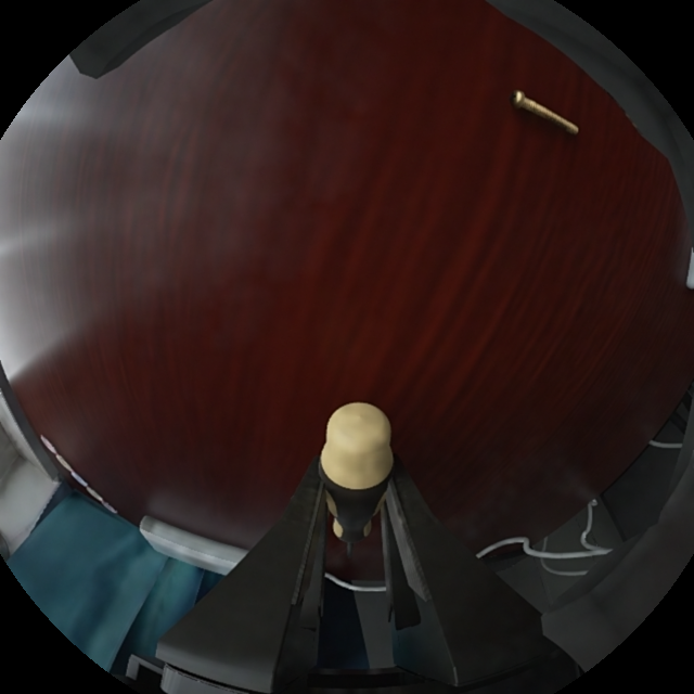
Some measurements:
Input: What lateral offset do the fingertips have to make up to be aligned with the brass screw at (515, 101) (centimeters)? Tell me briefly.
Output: That's 4.6cm to the right.
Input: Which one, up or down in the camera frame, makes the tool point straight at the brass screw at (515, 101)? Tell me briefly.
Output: Go up.
